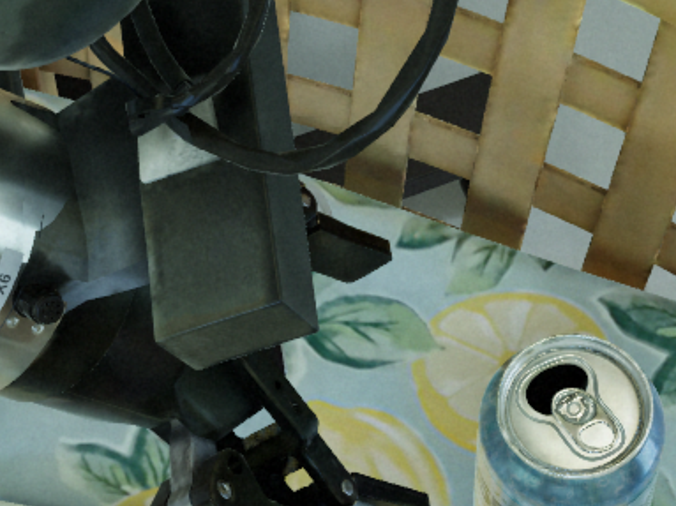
### Tell me the distance from the viewpoint to the drink can at (560, 425). Tell me briefly.
Roughly 32.6 inches from the viewpoint.

### camera-to-surface at (585, 73) minus camera-to-surface at (292, 215)? Answer in a sentence.
The gap is 12.9 inches.

### which is deeper the surface at (426, 97) or the surface at (115, 53)
Answer in a sentence.
The surface at (426, 97) is farther.

